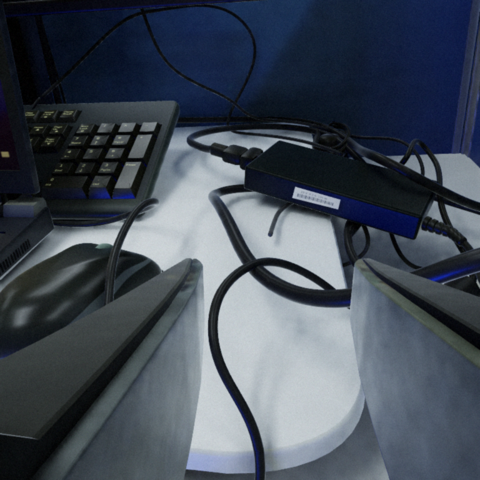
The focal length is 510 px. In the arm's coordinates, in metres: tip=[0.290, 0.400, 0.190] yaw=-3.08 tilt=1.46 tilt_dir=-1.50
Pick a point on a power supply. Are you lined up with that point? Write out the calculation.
Power supply: pixel (292, 171)
Spot straight below the gripper: below the image
Gap right in the image: about 0.028 m
Gap up in the image: about 0.266 m
Image right, in the arm's axes = (cos(yaw), sin(yaw)) = (cos(-3.08), sin(-3.08)) = (-0.998, -0.062)
Image up, in the arm's axes = (-sin(yaw), cos(yaw)) = (0.062, -0.998)
Move = gap right * image right + gap up * image up = 0.028 * (-0.998, -0.062) + 0.266 * (0.062, -0.998) = (-0.011, -0.267) m
Goal = tip + move = (0.290, 0.400) + (-0.011, -0.267) = (0.279, 0.133) m
Length of the move = sqrt((-0.011)^2 + (-0.267)^2) = 0.267 m
Lined up (within 0.02 m)? 0.267 >= 0.02, so no
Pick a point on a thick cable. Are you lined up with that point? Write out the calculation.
Thick cable: pixel (337, 300)
Spot straight below the gripper: below the image
Gap right in the image: about 0.026 m
Gap up in the image: about 0.065 m
Image right, in the arm's axes = (cos(yaw), sin(yaw)) = (cos(-3.08), sin(-3.08)) = (-0.998, -0.062)
Image up, in the arm's axes = (-sin(yaw), cos(yaw)) = (0.062, -0.998)
Move = gap right * image right + gap up * image up = 0.026 * (-0.998, -0.062) + 0.065 * (0.062, -0.998) = (-0.022, -0.066) m
Goal = tip + move = (0.290, 0.400) + (-0.022, -0.066) = (0.268, 0.334) m
Length of the move = sqrt((-0.022)^2 + (-0.066)^2) = 0.070 m
Lined up (within 0.02 m)? 0.070 >= 0.02, so no
